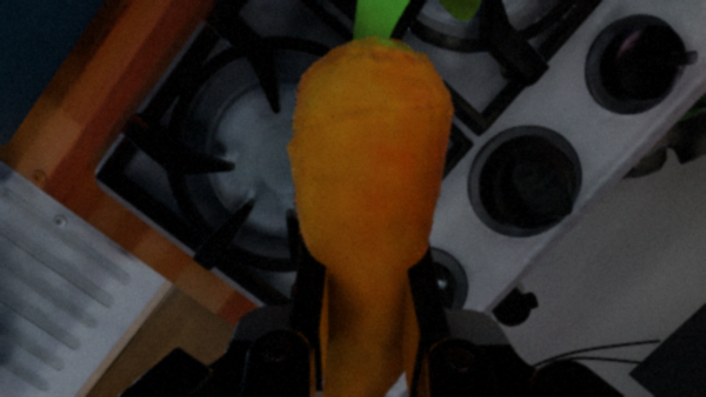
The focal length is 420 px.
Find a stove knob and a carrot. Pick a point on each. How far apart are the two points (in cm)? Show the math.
Stove knob: pixel (640, 77), depth ≈ 19.8 cm
Carrot: pixel (377, 90), depth ≈ 9.0 cm
Offset across the image ≈ 13.6 cm
Depth offset = 19.8 - 9.0 = 10.8 cm
Straight-line distance = √(offset across the image² + depth offset²) = √(13.6² + 10.8²) = 17.4 cm
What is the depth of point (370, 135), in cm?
9.0
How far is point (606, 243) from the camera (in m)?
0.831
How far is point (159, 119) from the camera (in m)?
0.210
